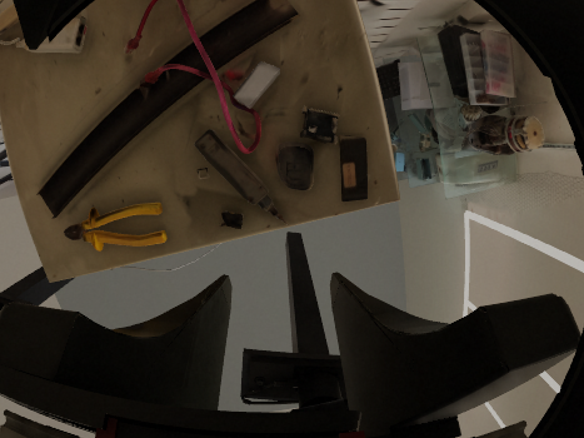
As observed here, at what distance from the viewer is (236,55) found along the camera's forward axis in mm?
331

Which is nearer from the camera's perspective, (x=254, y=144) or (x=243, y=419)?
(x=243, y=419)

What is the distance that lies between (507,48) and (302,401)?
1.078 m

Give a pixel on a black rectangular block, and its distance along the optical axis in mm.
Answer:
[349,172], 368 mm

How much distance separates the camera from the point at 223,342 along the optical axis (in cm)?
12.7

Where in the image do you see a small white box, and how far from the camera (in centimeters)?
[258,75], 32.0 centimeters

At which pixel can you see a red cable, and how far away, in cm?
(149, 78), 30.9 cm

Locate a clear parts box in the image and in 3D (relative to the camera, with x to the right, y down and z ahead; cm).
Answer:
(490,46), at (60.7, -52.2, 71.1)

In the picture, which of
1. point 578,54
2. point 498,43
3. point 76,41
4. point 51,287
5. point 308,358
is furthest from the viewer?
point 498,43

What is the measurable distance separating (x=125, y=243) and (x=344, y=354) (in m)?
0.341

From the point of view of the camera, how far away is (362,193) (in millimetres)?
375

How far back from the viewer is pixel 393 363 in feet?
0.225

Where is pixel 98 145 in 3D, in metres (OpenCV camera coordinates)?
(-0.254, -0.097, 0.346)

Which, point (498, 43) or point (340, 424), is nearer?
point (340, 424)

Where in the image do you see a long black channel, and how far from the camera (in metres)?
(78, 164), 0.350 metres

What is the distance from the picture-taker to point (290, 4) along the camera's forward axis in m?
0.316

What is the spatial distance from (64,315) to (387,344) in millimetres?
72

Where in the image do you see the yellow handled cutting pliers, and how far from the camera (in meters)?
[103, 238], 0.357 meters

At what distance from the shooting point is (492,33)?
0.699 metres

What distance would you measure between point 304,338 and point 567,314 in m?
0.517

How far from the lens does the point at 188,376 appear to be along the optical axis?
8.1 cm

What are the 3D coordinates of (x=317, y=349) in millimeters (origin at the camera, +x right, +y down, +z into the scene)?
(42, 216, 484)

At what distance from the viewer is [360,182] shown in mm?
372
